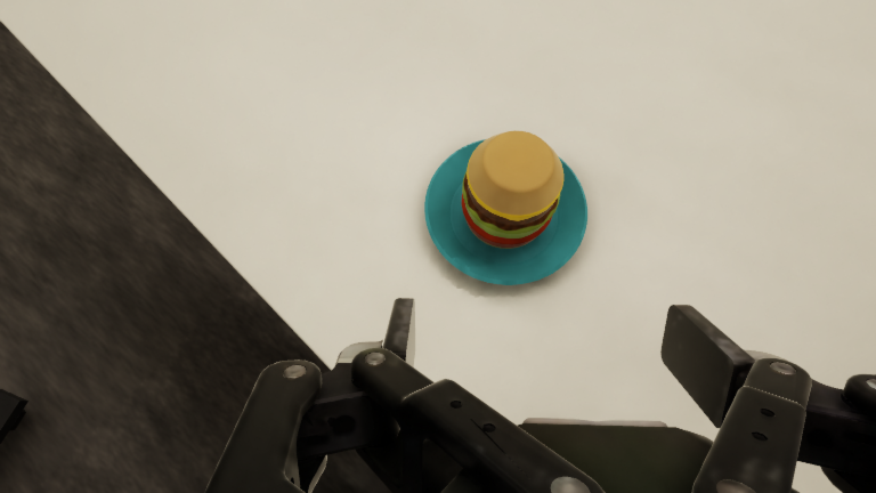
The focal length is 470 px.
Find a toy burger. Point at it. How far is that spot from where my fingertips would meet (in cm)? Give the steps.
Where the fingertips would meet: pixel (533, 309), depth ≈ 17.3 cm
Toy burger: pixel (504, 203), depth ≈ 22.8 cm
Ahead = object depth - fingertip depth = 22.8 - 17.3 = 5.5 cm
Right of the fingertips ≈ -0.3 cm
Down from the fingertips ≈ -4.4 cm
Distance = sqrt(ahead^2 + right^2 + down^2) = sqrt(5.5^2 + (-0.3)^2 + (-4.4)^2) = 7.0 cm
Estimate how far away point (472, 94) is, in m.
0.321
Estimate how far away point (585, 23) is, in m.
0.343
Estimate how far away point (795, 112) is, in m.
0.312
